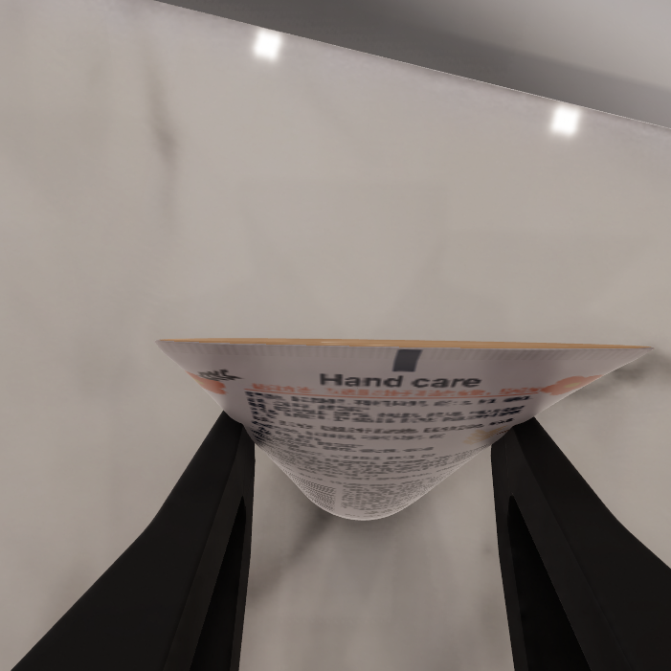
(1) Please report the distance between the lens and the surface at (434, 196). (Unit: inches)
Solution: 8.5 in
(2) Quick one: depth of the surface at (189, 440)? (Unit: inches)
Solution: 7.8 in
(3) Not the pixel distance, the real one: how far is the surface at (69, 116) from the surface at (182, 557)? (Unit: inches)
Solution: 6.5 in
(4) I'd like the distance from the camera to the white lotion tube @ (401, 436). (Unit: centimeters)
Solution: 11.4 cm
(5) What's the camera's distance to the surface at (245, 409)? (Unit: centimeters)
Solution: 10.9 cm
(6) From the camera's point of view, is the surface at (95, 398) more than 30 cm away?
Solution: No
